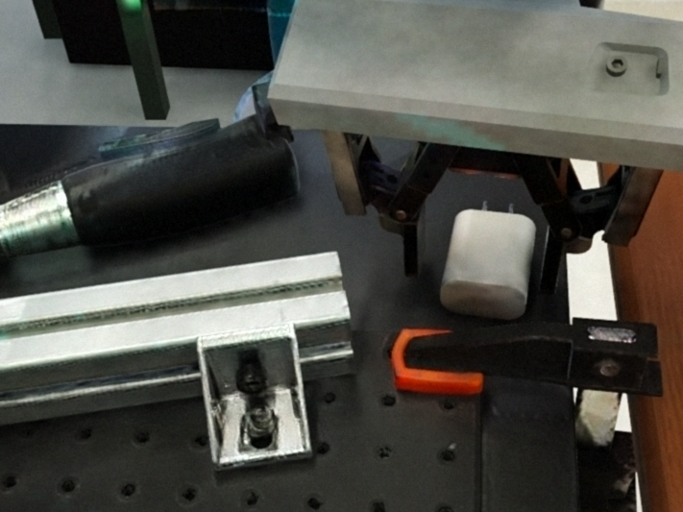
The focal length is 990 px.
the black orange clamp at pixel <599, 358> depth (from camera)	16 inches.
camera-to-white charger at pixel <488, 237> distance	18 inches.
the spot at pixel <443, 495>/the spot at pixel <650, 280> farther from lens	The spot at pixel <650, 280>.
camera depth of the spot at pixel <189, 10>	73 inches.
the spot at pixel <151, 482> depth value	16 inches.
estimated depth of the spot at pixel <613, 409>	17 inches.
the spot at pixel <664, 34> distance to camera	11 inches.
the spot at pixel <470, 20> distance to camera	12 inches.
